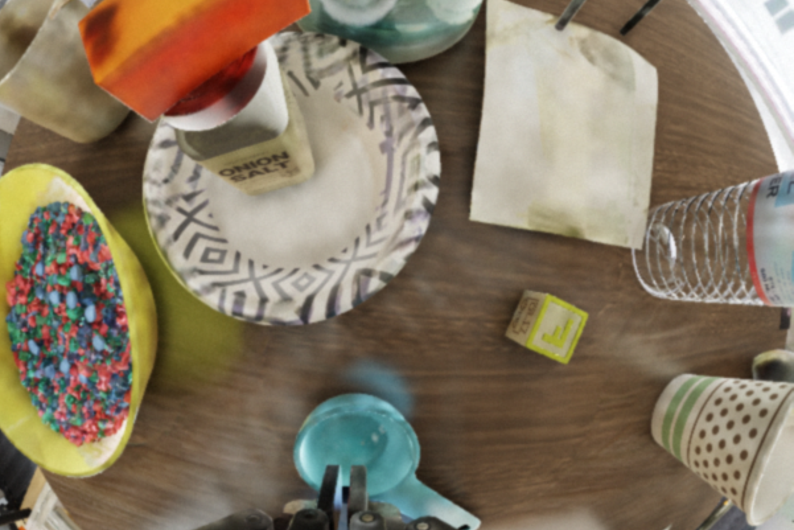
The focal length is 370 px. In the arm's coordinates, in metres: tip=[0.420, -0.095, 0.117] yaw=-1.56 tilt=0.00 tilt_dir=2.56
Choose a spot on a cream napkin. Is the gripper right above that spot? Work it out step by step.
Cream napkin: at (580, 93)
Where the gripper would land: (351, 440)
Error right in the image ≈ 0.135 m
Error up in the image ≈ 0.200 m
Image right, in the arm's axes = (cos(yaw), sin(yaw)) = (cos(-1.56), sin(-1.56)) = (0.011, -1.000)
Image up, in the arm's axes = (-sin(yaw), cos(yaw)) = (1.000, 0.011)
Move = error right × image right + error up × image up = 0.135 × (0.011, -1.000) + 0.200 × (1.000, 0.011) = (0.201, -0.133) m
Target = tip + move = (0.420, -0.095) + (0.201, -0.133) = (0.621, -0.228) m
Distance to move = √(0.201² + (-0.133)²) = 0.241 m
Lined up (within 0.02 m)? 0.241 ≥ 0.02, so no
